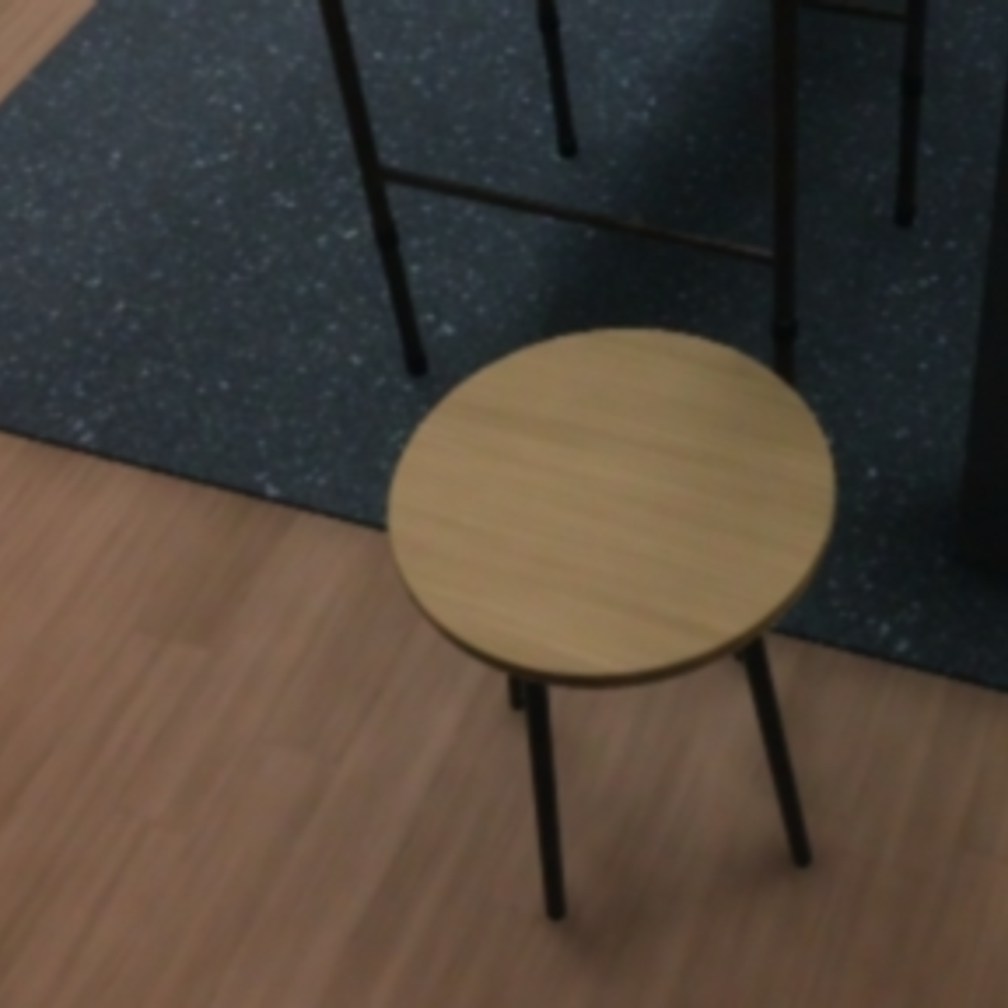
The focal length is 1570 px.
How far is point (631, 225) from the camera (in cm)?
156.6
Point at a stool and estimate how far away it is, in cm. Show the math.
Pixel: (652, 502)
Edge pixels: (458, 649), (815, 573)
Span in the image = sqrt((815 - 458)^2 + (649 - 573)^2) = 365 px
Physical span: about 25.9 cm
Depth = focal length * physical span / span in the image = 1570 * 25.9 / 365 = 111.4 cm
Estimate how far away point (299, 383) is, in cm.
191.2
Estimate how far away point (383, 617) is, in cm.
168.7
